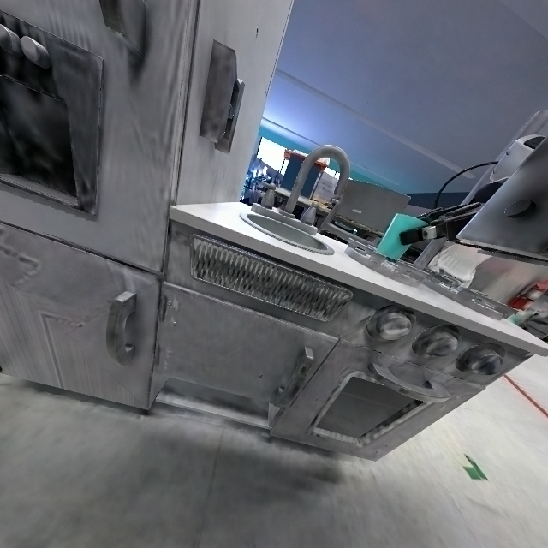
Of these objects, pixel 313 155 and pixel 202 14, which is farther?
pixel 313 155

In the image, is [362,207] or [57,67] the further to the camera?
[362,207]

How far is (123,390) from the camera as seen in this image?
0.29 meters

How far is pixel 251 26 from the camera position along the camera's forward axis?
190 millimetres

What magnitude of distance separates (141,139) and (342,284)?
0.24 meters

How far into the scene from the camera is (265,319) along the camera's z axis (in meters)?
0.21

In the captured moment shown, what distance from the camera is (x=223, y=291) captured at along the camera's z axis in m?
0.20

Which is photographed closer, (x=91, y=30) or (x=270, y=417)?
(x=91, y=30)

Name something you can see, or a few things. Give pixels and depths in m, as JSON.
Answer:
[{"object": "toy oven door", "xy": [372, 389], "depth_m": 0.280}, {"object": "faucet spout", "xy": [345, 167], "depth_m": 0.316}, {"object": "teal cup", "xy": [391, 247], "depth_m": 0.278}, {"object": "toy cabinet door", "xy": [84, 315], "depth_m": 0.226}, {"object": "toy sink bowl", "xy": [294, 235], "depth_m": 0.342}]

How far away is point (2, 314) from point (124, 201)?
277mm

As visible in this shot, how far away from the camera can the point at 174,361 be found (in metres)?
0.26

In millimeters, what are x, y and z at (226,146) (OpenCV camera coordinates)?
(-58, -156, 201)

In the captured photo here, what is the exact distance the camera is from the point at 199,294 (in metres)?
0.20

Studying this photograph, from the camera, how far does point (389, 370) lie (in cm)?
24.7

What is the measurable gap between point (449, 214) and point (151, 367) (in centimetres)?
51.3

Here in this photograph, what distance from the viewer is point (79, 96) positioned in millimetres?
130

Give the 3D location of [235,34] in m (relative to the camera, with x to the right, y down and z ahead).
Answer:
(-0.039, -0.243, 0.167)

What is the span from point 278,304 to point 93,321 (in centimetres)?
26.0
